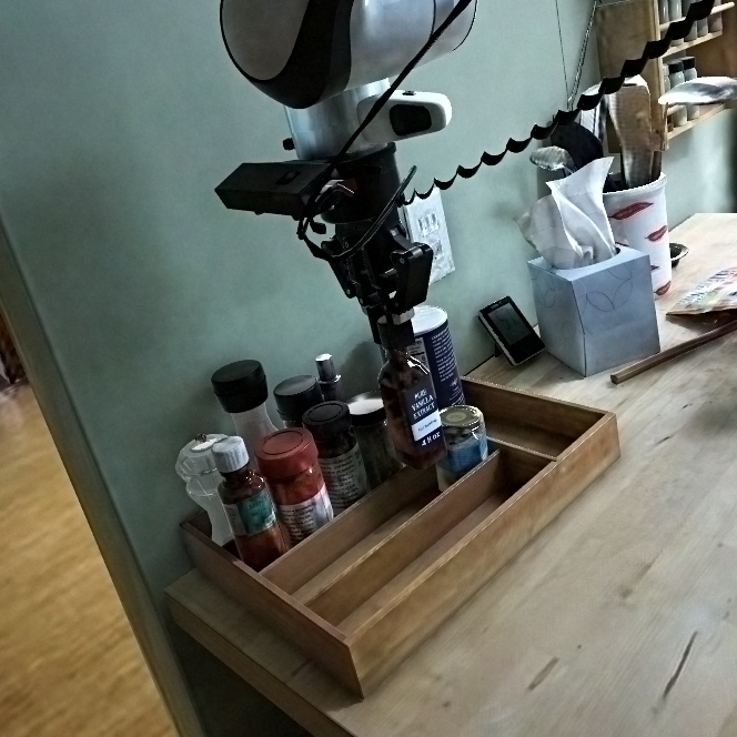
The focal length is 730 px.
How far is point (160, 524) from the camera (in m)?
0.701
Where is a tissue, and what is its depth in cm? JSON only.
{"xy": [562, 205], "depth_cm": 89.6}
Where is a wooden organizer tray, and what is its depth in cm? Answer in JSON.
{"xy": [387, 563], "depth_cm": 63.2}
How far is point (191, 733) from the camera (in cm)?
80.2
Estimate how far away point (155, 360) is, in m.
0.685
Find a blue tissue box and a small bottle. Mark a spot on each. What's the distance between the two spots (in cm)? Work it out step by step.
Blue tissue box: at (623, 314), depth ≈ 90.1 cm
Small bottle: at (259, 518), depth ≈ 63.4 cm
Gap across the image ≈ 44.4 cm
Depth gap = 90.1 - 63.4 = 26.7 cm
Total distance = √(gap across the image² + depth gap²) = √(44.4² + 26.7²) = 51.8 cm
